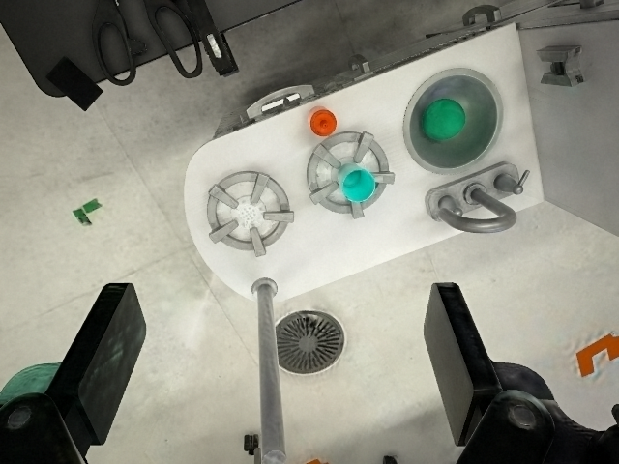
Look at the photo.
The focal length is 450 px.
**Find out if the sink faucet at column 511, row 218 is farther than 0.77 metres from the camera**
Nope

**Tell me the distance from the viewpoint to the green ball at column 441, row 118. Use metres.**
0.709 metres

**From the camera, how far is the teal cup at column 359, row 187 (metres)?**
0.696 metres

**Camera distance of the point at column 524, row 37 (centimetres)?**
66.2 centimetres

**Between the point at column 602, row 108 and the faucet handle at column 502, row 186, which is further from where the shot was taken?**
The faucet handle at column 502, row 186

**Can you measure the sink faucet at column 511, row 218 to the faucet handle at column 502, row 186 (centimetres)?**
13.0 centimetres

